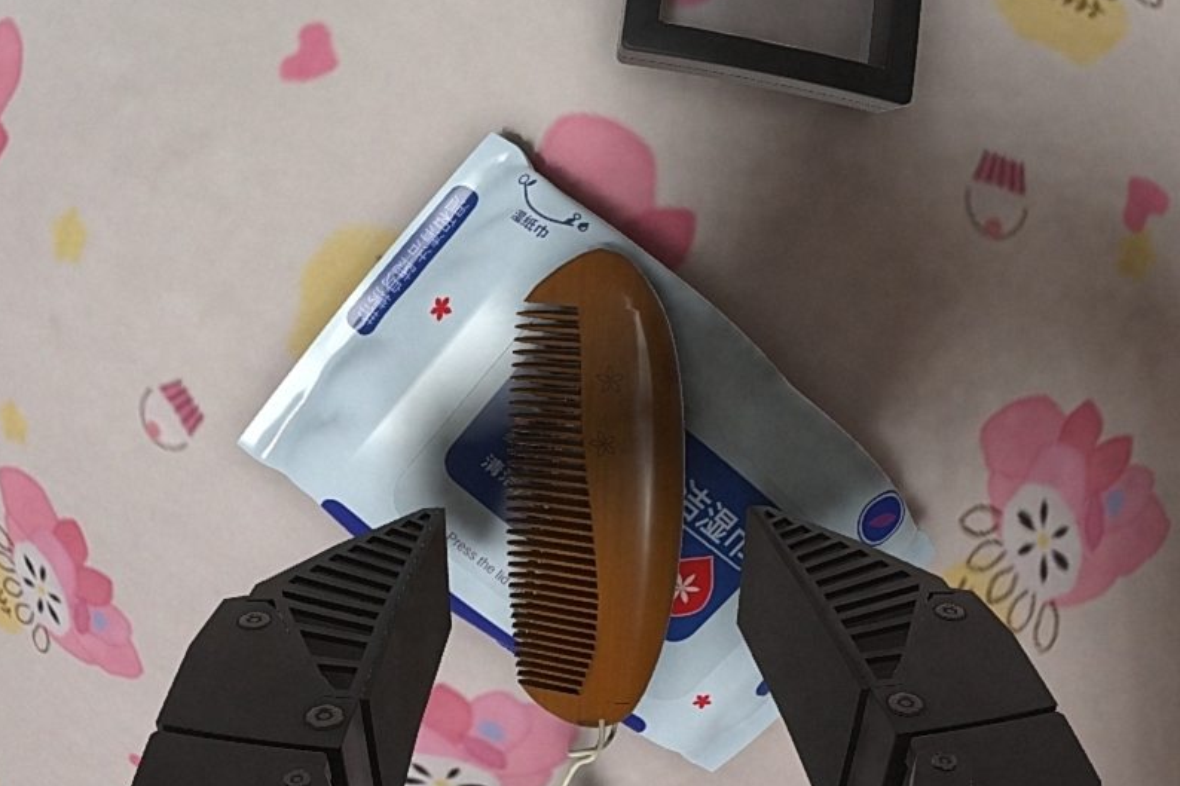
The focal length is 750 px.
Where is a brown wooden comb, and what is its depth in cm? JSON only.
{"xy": [626, 511], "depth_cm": 16.5}
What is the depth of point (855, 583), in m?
0.112
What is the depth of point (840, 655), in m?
0.093
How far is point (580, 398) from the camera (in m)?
0.163
